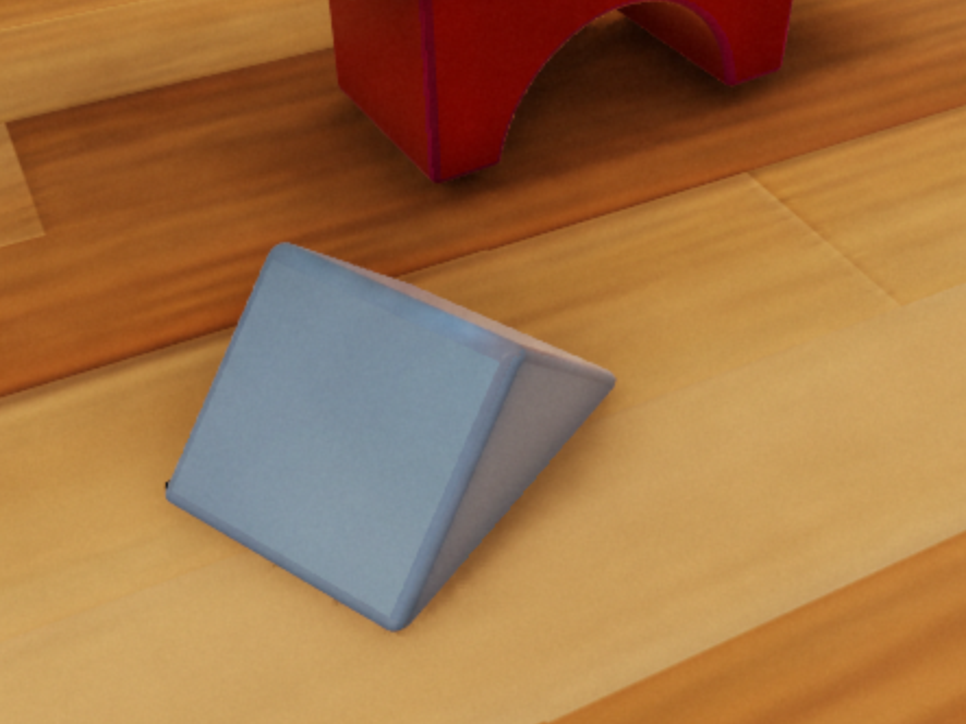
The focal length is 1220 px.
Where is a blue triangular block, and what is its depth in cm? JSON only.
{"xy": [391, 480], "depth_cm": 11.1}
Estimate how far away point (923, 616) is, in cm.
11.1
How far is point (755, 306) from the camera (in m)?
0.14
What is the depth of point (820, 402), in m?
0.13
